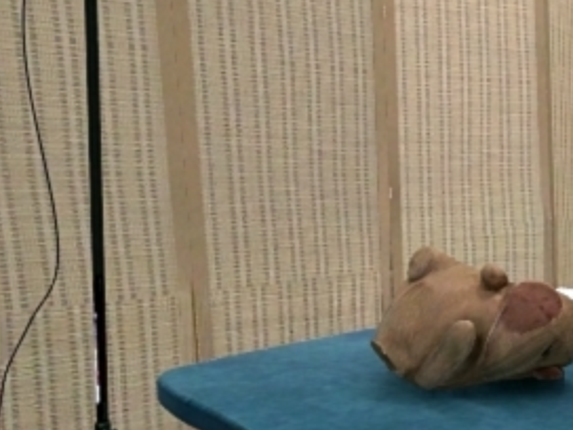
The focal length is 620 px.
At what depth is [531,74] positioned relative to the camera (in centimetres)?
166.8

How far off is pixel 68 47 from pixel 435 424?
3.641 feet

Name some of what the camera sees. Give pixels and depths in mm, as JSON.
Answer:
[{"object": "brown plush toy", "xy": [437, 321], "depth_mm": 611}]

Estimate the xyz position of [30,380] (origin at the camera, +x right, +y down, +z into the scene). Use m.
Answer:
(-0.484, 0.331, 1.351)

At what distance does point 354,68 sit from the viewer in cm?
156.9

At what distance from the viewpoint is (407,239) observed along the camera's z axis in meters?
1.617

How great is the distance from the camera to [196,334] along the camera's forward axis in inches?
56.92

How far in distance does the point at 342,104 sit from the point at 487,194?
471mm

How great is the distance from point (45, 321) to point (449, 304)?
3.212 feet

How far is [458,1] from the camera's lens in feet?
5.339

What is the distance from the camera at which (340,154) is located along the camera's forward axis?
61.39 inches

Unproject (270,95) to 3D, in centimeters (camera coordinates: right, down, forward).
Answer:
(-2.0, -27.0, 149.7)

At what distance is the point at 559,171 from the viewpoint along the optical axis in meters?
1.736

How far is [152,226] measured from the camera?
141.5cm
